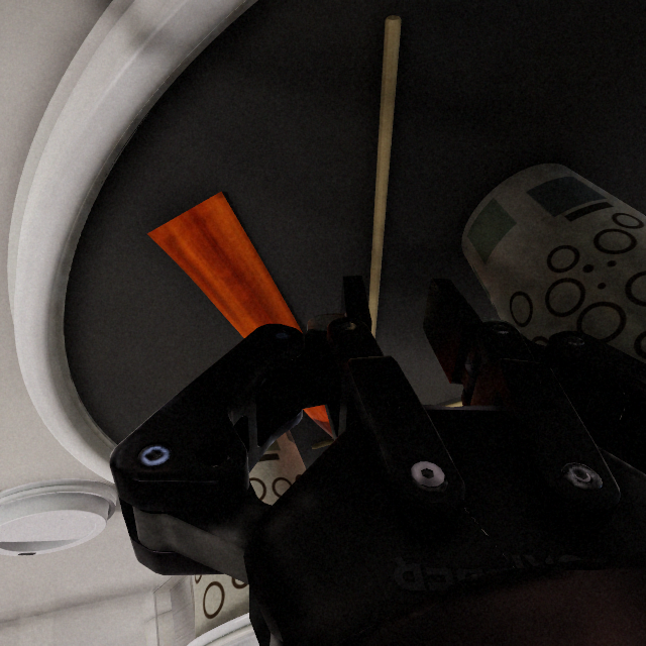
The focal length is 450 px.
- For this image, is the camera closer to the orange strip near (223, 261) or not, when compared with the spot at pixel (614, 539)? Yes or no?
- no
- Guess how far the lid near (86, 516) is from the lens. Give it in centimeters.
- 31.9 centimetres
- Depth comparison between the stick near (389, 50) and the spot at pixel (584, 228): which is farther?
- the spot at pixel (584, 228)
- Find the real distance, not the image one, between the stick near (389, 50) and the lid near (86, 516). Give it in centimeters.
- 34.0 centimetres
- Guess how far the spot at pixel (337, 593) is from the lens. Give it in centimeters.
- 6.2 centimetres
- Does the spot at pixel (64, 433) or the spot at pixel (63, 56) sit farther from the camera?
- the spot at pixel (64, 433)
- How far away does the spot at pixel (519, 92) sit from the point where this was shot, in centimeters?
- 16.9 centimetres
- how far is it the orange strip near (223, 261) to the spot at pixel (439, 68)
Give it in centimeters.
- 10.2 centimetres
